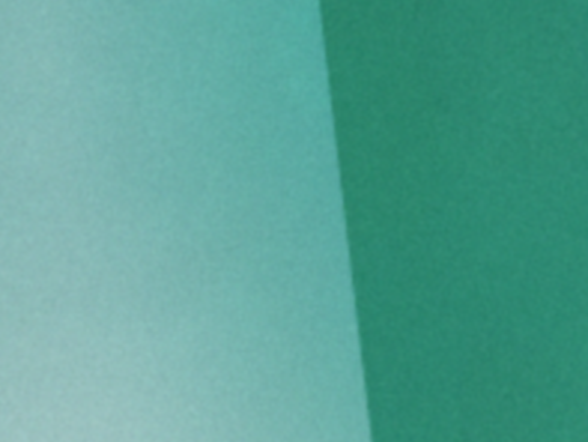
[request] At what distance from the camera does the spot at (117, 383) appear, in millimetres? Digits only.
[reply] 224
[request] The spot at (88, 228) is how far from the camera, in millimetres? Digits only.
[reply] 221
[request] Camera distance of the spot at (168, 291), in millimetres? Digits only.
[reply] 223
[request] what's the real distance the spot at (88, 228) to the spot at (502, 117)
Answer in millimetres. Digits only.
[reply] 45
